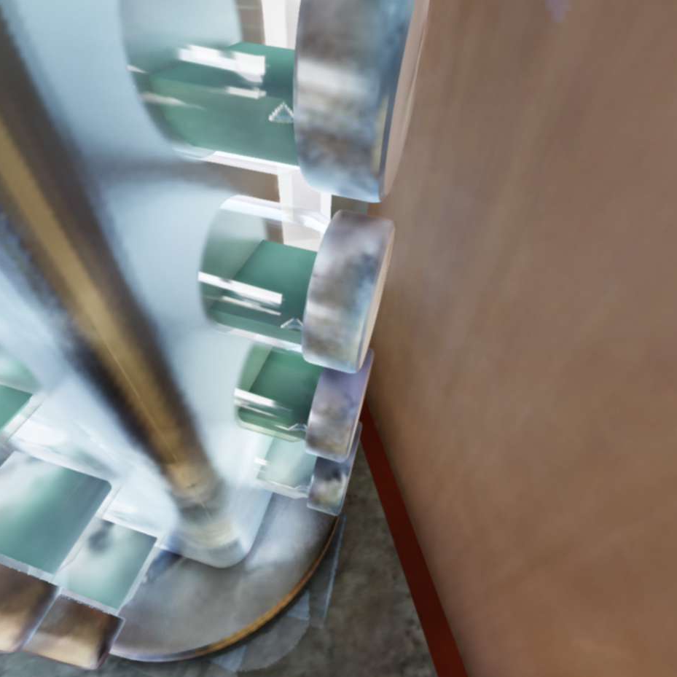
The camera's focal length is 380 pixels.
**Are the camera and the spot at pixel [186, 171] separated by more than 20 centimetres?
[A] No
[B] Yes**
[A] No

**Tell which is farther away: the spot at pixel [64, 624] or the spot at pixel [6, 272].
[A] the spot at pixel [64, 624]
[B] the spot at pixel [6, 272]**
[A] the spot at pixel [64, 624]

**What's the depth of the spot at pixel [216, 383] in this frame?
[A] 37.9 centimetres
[B] 21.7 centimetres
[C] 12.5 centimetres**
[C] 12.5 centimetres

**What's the camera depth reading for the spot at pixel [170, 524]?
[A] 72.5 centimetres
[B] 16.2 centimetres
[C] 34.3 centimetres
[D] 7.6 centimetres**
[B] 16.2 centimetres

**I want to know how far the spot at pixel [53, 265] is from the camera.
[A] 10.0 centimetres
[B] 6.5 centimetres**
[B] 6.5 centimetres

**What's the range from the camera to the spot at pixel [188, 551]?
[A] 19.2 centimetres
[B] 31.2 centimetres**
[A] 19.2 centimetres

**What's the straight distance from the spot at pixel [64, 624] over to the spot at pixel [6, 272]?
[A] 4.5 centimetres
[B] 13.6 centimetres
[C] 7.9 centimetres**
[B] 13.6 centimetres

